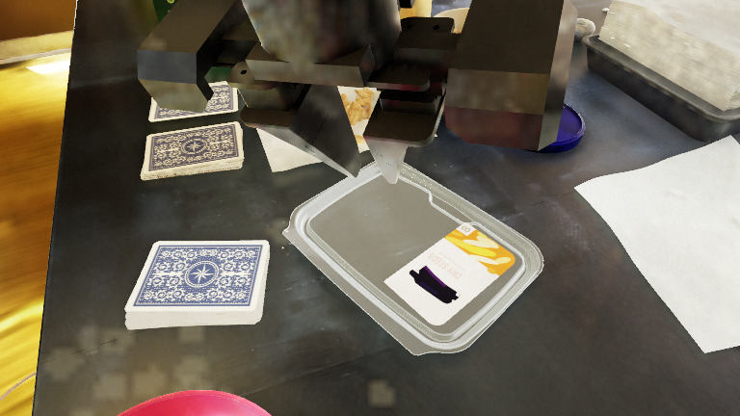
Query: What's the range from the camera to pixel (443, 29)?
(a) 0.192 metres (b) 0.043 metres (c) 0.090 metres
Result: a
Query: Can you see whether the black napkin holder @ (673, 107) or the clear lid @ (421, 236) is farther from the camera?
(a) the black napkin holder (b) the clear lid
Result: a
Query: I'd like to know the distance between the clear lid @ (421, 236) and the black napkin holder @ (673, 107).
(a) 0.214 metres (b) 0.309 metres
Result: b
Query: I'd like to know the distance between pixel (493, 267) and pixel (690, 9).
(a) 0.665 metres (b) 2.138 metres (c) 1.192 metres (d) 0.371 metres
Result: d
Query: How far is pixel (26, 236) from me, looking through this camera?
(a) 0.702 metres (b) 1.358 metres
Result: b
Query: Identify whichever of pixel (462, 103) and pixel (493, 267) lies farther from the camera.
(a) pixel (462, 103) (b) pixel (493, 267)
Result: b
Query: What is the depth value of pixel (165, 320)?
(a) 0.305 metres (b) 0.149 metres (c) 0.624 metres
Result: a
Query: At what distance from the camera does pixel (690, 9) appear?
(a) 0.471 metres (b) 0.993 metres
Result: a
